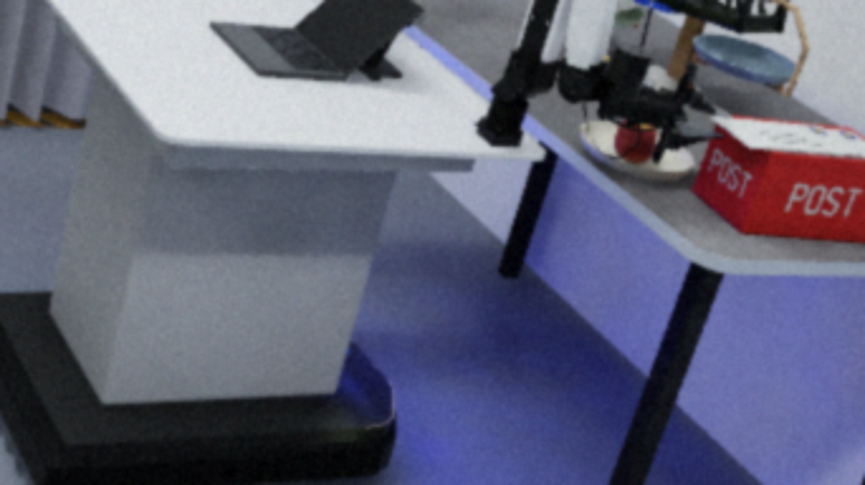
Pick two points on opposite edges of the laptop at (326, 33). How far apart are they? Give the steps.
Actual size ≈ 32.6 cm
Opposite edges: (245, 63), (414, 2)
Apparent size = √((414 - 245)² + (63 - 2)²) = 180 px
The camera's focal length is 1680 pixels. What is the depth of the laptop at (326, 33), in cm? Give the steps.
Distance = focal length × actual size / apparent size = 1680 × 32.6 / 180 = 304.3 cm
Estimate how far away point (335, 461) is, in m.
3.047
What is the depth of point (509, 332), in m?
3.878
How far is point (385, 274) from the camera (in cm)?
402.2
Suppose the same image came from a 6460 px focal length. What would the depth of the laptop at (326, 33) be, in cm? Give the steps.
Distance = focal length × actual size / apparent size = 6460 × 32.6 / 180 = 1170.0 cm
